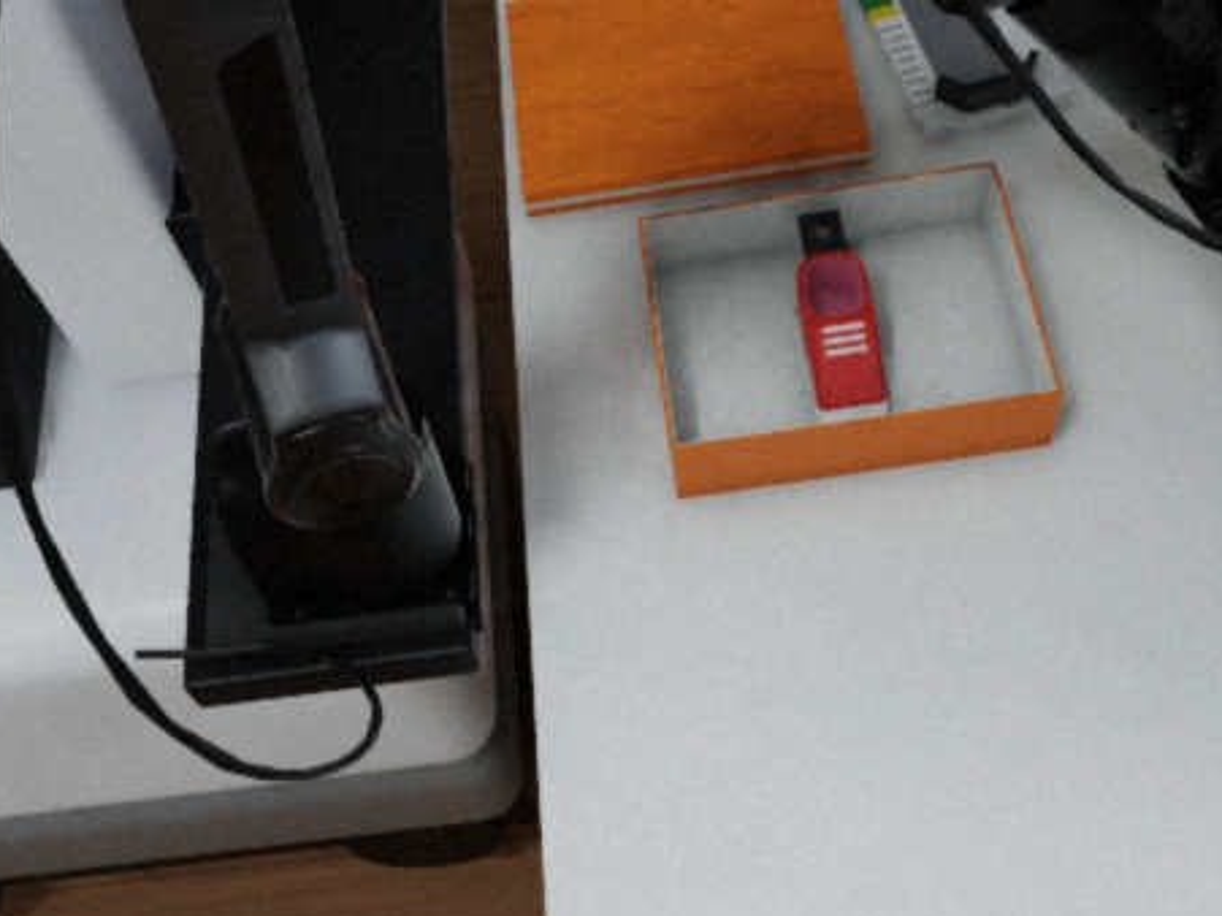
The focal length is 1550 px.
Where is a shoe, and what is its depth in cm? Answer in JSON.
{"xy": [849, 369], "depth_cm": 76.8}
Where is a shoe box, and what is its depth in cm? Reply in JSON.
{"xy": [716, 310], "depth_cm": 82.9}
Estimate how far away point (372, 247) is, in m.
0.824
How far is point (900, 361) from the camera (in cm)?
79.8
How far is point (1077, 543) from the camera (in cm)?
74.0
